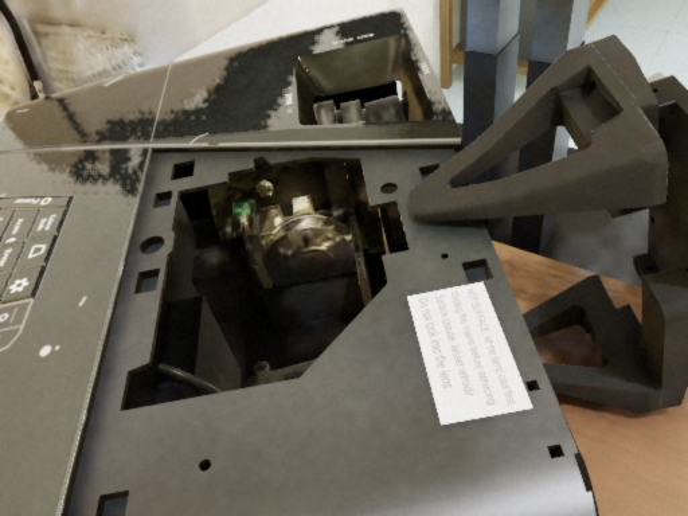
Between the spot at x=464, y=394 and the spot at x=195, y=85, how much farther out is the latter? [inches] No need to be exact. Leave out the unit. 6
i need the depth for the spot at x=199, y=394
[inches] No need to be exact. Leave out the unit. 8
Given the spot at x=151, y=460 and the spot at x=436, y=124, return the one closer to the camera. spot at x=151, y=460
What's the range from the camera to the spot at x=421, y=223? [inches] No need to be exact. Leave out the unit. 8
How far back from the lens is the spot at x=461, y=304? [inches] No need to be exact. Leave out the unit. 7
